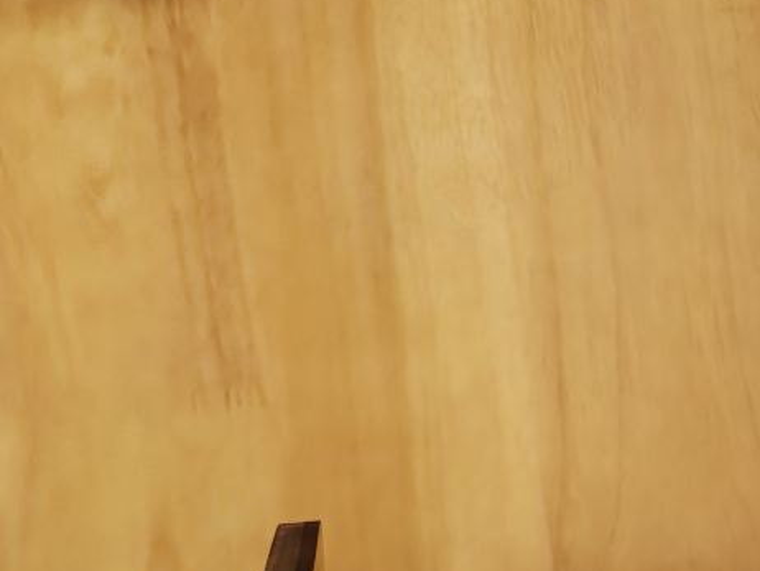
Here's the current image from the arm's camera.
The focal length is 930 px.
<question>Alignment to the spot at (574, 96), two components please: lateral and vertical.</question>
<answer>Right by 0.027 m, then up by 0.079 m.</answer>
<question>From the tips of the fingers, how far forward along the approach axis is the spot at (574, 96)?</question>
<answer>0.142 m.</answer>
